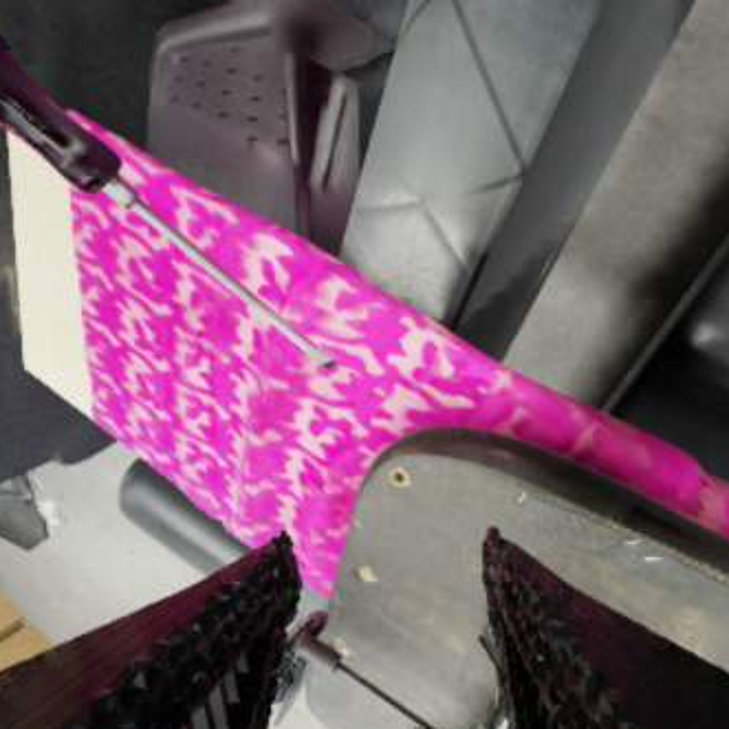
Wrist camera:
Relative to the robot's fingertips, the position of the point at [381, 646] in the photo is lower.
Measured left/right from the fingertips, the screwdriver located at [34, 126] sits 13.3 centimeters left.
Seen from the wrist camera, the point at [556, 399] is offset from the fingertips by 11.8 centimeters right.
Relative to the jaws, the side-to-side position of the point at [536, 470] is 8.9 centimeters right.
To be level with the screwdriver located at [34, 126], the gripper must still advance 9.6 centimeters.
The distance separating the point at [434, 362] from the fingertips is 27.9 centimeters.
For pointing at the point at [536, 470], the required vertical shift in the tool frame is down.
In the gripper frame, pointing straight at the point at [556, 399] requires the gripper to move down.
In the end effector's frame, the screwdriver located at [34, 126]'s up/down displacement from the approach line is 11.3 centimeters up.
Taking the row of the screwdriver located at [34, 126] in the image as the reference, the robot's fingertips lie below it.
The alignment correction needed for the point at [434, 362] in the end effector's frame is 2.2 centimeters right and 2.1 centimeters down.
